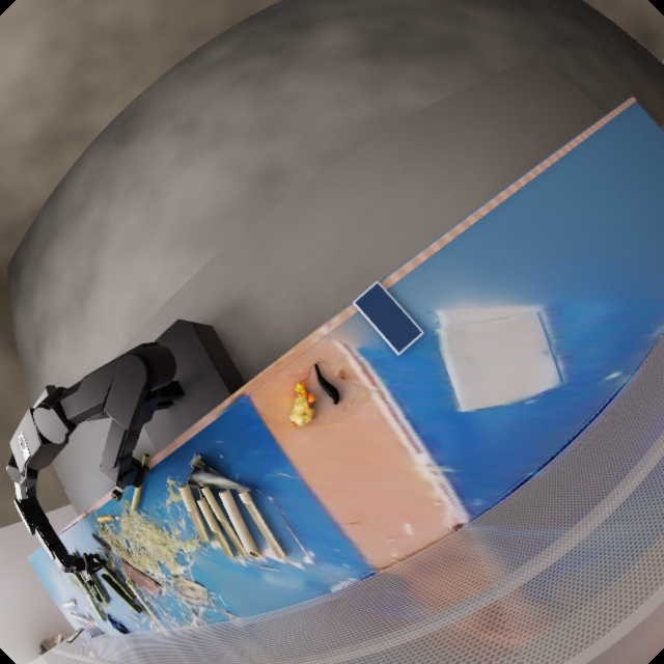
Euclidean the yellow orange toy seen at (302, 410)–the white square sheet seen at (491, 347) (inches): 17.8
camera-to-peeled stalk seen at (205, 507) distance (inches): 28.6
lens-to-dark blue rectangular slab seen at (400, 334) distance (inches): 27.0
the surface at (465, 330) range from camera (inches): 26.3
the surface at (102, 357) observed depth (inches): 73.5
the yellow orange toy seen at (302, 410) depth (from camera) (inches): 27.4
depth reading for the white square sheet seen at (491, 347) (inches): 25.7
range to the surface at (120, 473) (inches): 23.6
